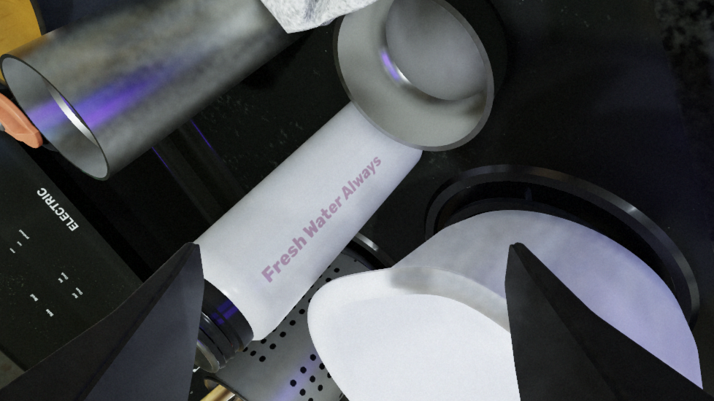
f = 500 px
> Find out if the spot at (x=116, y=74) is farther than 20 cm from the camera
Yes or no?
Yes
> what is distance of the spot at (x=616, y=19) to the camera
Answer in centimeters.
About 25.8 cm
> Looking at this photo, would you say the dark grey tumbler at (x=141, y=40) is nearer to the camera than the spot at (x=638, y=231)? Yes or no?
Yes
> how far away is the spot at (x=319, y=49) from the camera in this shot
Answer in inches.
About 15.5 in
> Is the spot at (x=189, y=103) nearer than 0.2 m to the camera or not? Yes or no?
No
